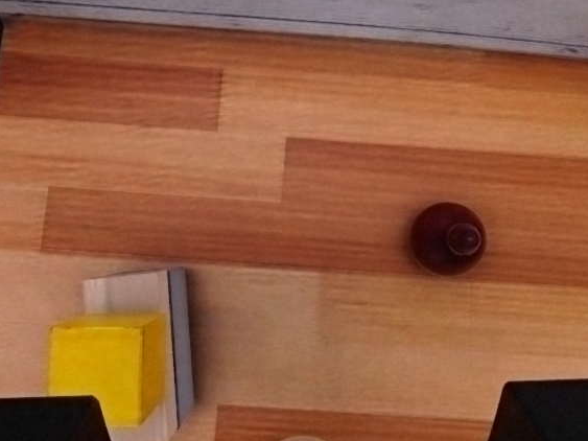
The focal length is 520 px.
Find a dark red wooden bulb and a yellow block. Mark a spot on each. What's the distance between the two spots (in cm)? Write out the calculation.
Dark red wooden bulb: at (461, 239), depth ≈ 19.5 cm
Yellow block: at (111, 368), depth ≈ 15.6 cm
Offset across the image ≈ 12.1 cm
Depth offset = 19.5 − 15.6 = 3.9 cm
Distance = √(offset across the image² + depth offset²) = √(12.1² + 3.9²) = 12.7 cm
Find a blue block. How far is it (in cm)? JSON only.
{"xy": [182, 379], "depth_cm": 20.6}
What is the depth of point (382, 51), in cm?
24.5
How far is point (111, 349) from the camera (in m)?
0.156
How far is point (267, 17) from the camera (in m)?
0.229
